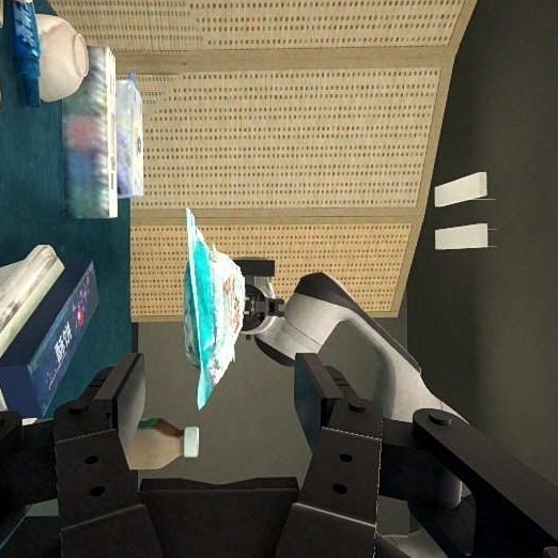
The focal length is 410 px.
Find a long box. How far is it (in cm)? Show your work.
Position in the image: (96, 186)
Edges: (62, 131), (116, 131)
Span in the image = 116 - 62 = 54 px
Real span ≈ 8.5 cm
Distance = focal length × real span / span in the image = 410 × 8.5 / 54 = 64.5 cm
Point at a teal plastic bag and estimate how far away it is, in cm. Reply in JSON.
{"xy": [202, 296], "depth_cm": 37.3}
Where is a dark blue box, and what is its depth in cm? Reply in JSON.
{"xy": [64, 322], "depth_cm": 38.7}
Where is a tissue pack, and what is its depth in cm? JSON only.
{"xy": [132, 148], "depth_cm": 71.6}
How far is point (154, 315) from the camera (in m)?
1.642
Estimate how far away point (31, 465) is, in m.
0.096
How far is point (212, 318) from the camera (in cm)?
37.7
